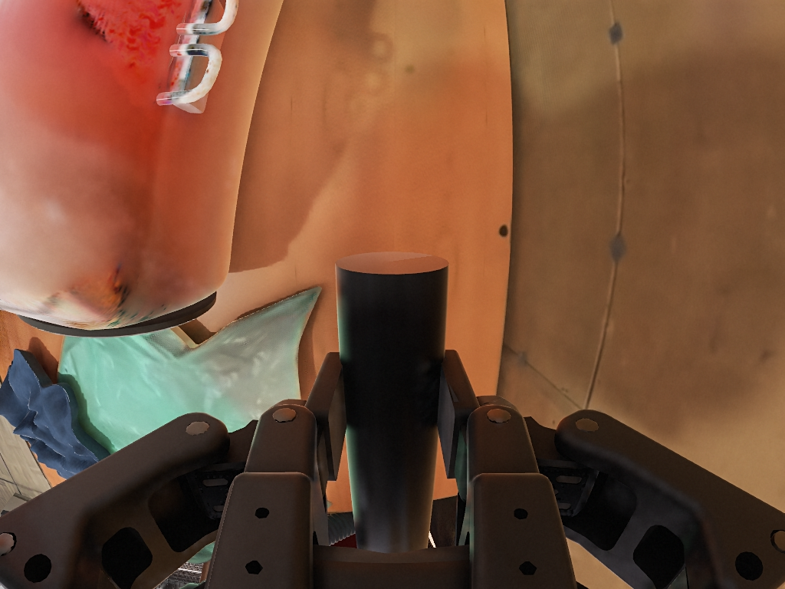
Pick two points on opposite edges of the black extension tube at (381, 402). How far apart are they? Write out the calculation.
Physical span ~ 2.7 cm
Opposite edges: (344, 402), (438, 402)
Span in the image = 438 - 344 = 94 px
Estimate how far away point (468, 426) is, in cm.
6.7
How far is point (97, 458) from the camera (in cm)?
23.7
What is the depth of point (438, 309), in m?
0.09
